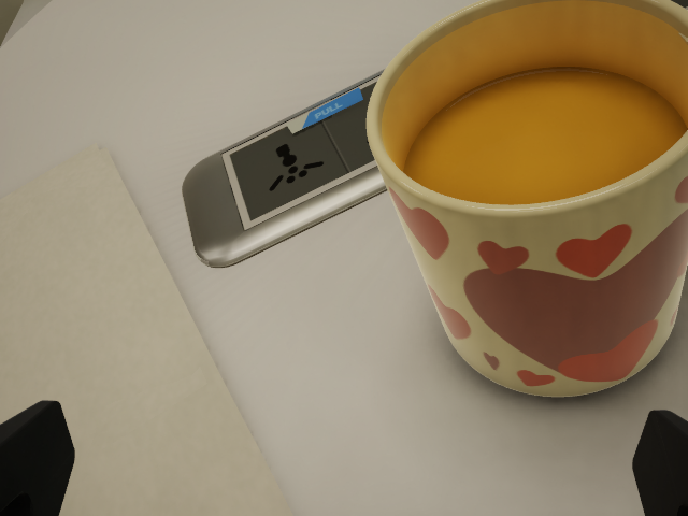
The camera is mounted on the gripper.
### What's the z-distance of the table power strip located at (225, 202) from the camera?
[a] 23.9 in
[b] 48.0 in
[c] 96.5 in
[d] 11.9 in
d

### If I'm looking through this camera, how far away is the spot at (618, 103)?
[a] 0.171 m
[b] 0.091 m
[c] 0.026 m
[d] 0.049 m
a

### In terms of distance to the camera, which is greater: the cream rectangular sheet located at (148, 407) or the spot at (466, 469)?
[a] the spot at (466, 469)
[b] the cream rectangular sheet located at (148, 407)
b

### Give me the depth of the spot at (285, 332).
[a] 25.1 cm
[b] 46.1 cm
a

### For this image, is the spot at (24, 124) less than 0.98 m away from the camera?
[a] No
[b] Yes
b

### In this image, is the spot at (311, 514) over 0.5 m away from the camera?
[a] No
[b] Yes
a

